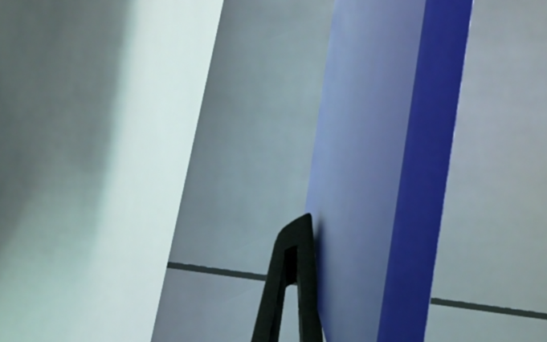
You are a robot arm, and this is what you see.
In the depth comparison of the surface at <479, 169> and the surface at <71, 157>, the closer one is the surface at <71, 157>.
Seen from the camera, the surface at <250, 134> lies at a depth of 325 mm.
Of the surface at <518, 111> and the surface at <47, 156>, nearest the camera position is the surface at <47, 156>.
